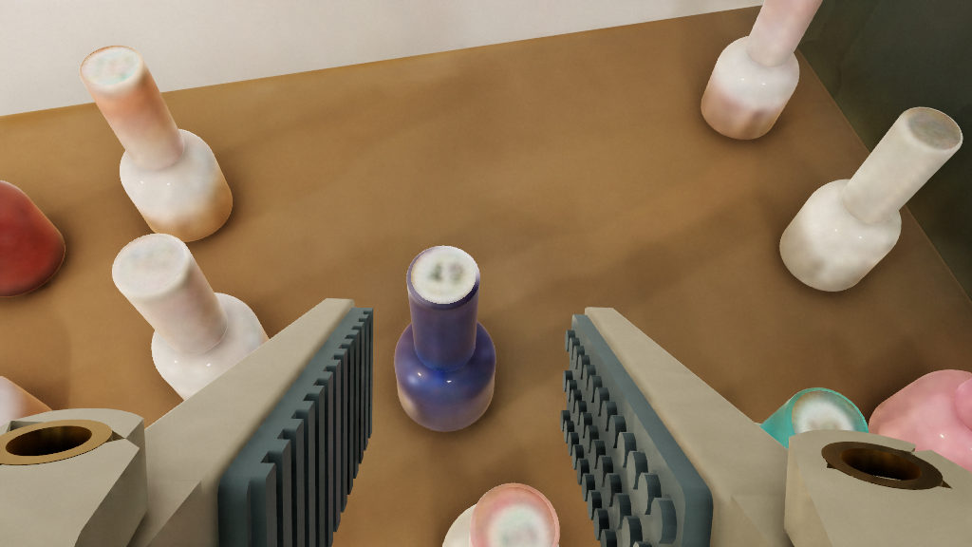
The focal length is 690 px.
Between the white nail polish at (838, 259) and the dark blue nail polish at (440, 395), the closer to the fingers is the dark blue nail polish.
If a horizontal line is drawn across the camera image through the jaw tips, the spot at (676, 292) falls above it.
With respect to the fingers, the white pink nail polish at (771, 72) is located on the right.
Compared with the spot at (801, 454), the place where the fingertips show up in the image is higher.
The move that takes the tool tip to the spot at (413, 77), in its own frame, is 2.3 centimetres to the left, 6.2 centimetres up and 19.7 centimetres forward.
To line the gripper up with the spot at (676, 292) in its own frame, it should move 7.1 centimetres to the right and 1.6 centimetres down.
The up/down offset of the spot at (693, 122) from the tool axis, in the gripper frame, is 4.3 centimetres up.
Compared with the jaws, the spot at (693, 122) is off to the right.
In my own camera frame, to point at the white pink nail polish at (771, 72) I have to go up.
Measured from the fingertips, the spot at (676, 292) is 15.3 centimetres away.
